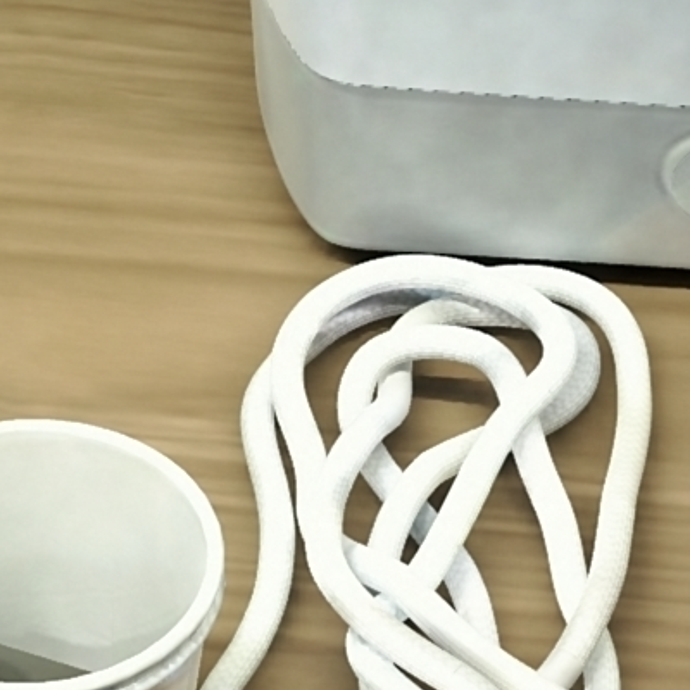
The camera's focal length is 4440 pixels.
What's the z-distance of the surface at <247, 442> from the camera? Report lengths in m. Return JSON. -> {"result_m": 0.804}
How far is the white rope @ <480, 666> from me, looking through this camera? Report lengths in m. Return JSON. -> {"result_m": 0.744}
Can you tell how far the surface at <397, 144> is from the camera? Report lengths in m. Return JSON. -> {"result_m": 0.820}
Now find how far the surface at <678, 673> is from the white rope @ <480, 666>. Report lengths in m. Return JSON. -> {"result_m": 0.045}
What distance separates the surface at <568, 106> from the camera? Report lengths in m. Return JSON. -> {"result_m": 0.809}
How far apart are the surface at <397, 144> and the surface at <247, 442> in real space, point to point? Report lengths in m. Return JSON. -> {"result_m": 0.063}
